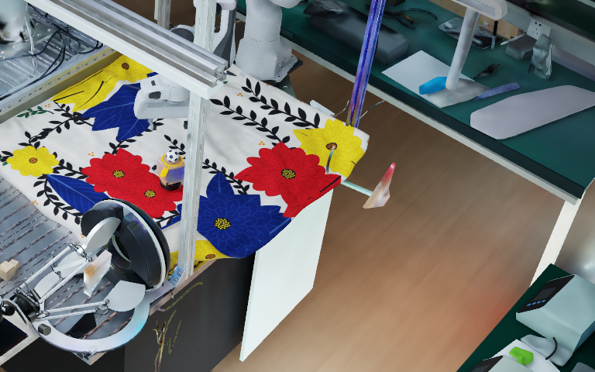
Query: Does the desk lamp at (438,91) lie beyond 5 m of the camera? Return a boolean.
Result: False
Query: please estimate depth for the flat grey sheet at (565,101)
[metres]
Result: 3.35 m
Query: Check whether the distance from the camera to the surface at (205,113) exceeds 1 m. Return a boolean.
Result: True
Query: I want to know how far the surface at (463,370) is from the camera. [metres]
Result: 2.40 m
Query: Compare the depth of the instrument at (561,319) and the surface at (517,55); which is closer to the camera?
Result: The instrument at (561,319)
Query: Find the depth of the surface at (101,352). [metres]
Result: 2.29 m
